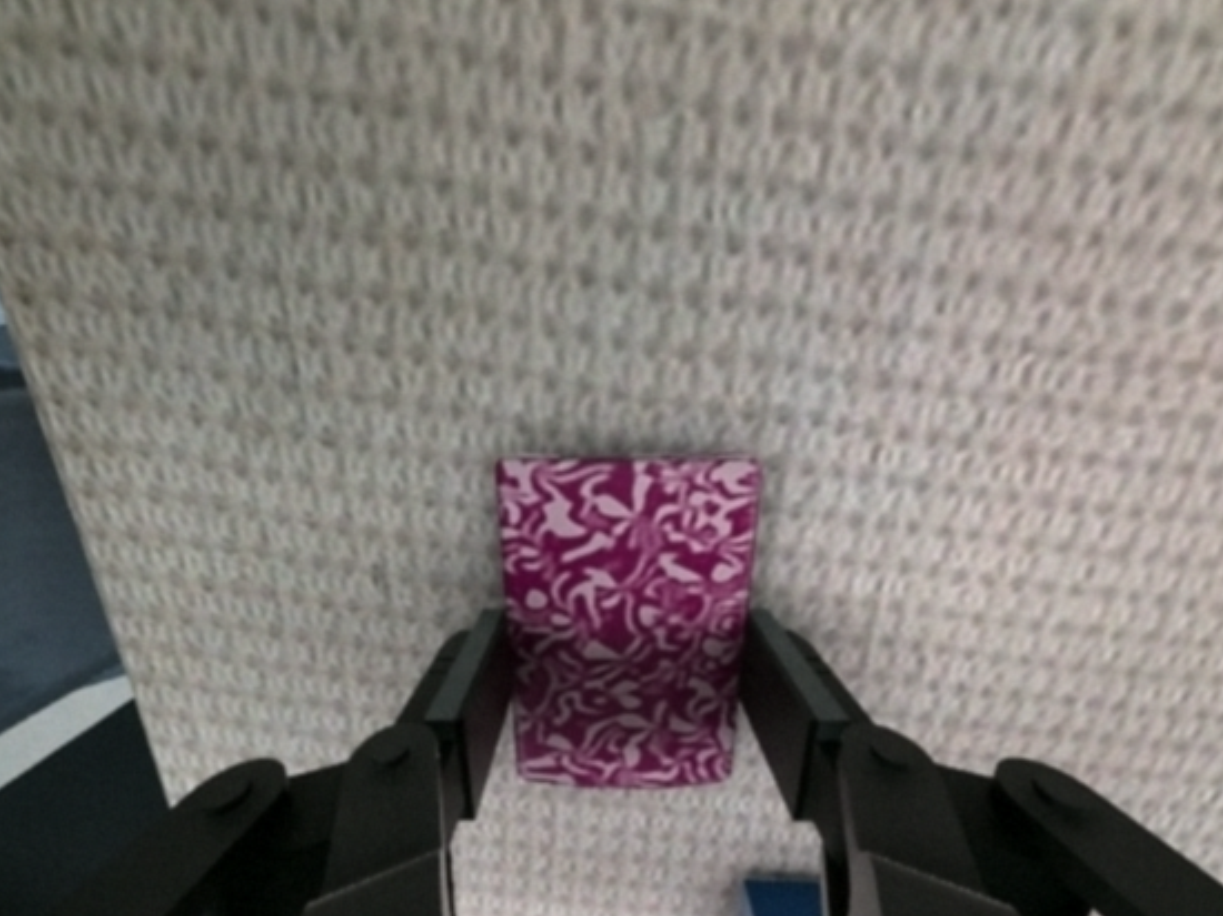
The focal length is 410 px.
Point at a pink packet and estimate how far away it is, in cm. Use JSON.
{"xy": [608, 556], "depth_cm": 9.0}
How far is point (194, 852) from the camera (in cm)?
4.8
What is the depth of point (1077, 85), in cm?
8.0
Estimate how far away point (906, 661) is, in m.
0.116
